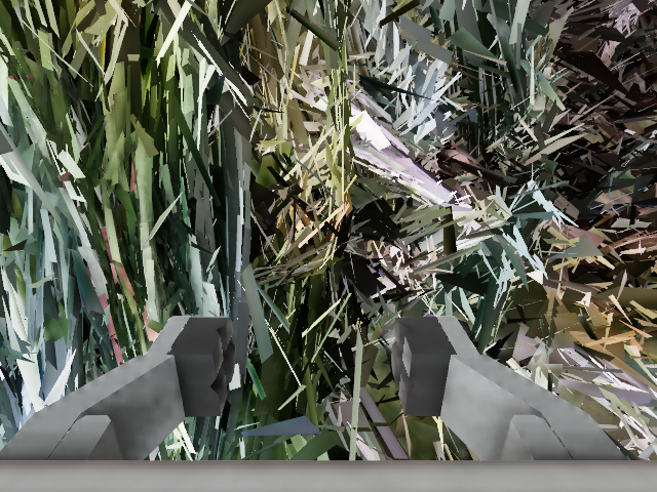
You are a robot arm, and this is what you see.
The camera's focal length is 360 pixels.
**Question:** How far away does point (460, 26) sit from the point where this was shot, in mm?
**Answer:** Depth: 381 mm.

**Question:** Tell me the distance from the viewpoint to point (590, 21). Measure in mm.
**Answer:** Point (590, 21) sits about 546 mm away.

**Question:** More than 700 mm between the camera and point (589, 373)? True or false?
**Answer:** false

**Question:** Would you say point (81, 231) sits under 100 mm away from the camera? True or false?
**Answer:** false

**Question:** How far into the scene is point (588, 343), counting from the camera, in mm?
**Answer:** Around 346 mm.

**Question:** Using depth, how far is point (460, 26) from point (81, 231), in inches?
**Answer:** ~15.6 in

